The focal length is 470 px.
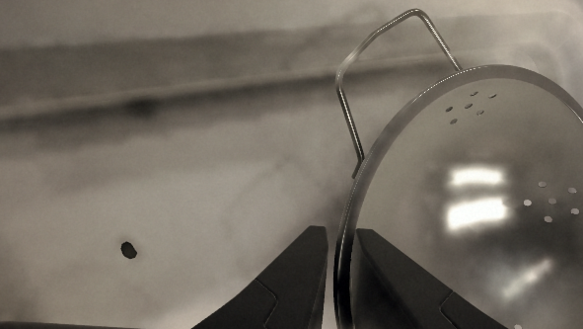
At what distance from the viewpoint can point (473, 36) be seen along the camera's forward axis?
147 mm

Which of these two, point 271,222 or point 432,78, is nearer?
point 271,222

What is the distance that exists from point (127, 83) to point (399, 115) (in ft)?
0.195

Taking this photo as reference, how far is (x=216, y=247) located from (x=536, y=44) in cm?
13.5

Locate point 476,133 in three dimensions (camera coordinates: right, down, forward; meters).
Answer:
(0.057, -0.009, 0.143)

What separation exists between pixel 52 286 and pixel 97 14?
0.206 feet

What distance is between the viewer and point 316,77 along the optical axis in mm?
138

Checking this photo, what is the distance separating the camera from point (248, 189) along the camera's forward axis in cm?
13.2

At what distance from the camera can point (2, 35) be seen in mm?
85

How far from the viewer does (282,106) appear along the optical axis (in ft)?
0.444

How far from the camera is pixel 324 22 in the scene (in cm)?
11.6

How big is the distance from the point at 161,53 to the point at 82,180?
0.037 m

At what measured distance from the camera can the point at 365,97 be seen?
0.148m

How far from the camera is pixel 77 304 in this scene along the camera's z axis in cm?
11.4

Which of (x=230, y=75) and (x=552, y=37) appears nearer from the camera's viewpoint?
(x=230, y=75)

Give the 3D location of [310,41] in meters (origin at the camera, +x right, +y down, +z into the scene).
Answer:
(0.005, -0.031, 0.118)

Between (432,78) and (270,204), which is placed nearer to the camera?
(270,204)
